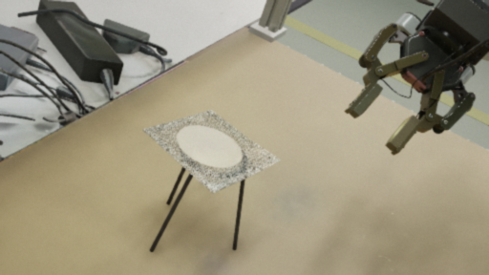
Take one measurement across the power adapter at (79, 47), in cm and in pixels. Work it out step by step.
Real size ≈ 7.5 cm
Edges: (65, 59), (99, 32)
Size in pixels = √((99 - 65)² + (59 - 32)²) = 43 px
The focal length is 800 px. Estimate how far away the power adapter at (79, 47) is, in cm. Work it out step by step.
Depth = focal length · real size / size in pixels = 800 · 7.5 / 43 = 139.5 cm
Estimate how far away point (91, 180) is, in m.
1.062
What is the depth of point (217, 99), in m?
1.355
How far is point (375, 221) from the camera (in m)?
1.198
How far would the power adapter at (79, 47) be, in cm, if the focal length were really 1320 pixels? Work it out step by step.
Depth = focal length · real size / size in pixels = 1320 · 7.5 / 43 = 230.2 cm
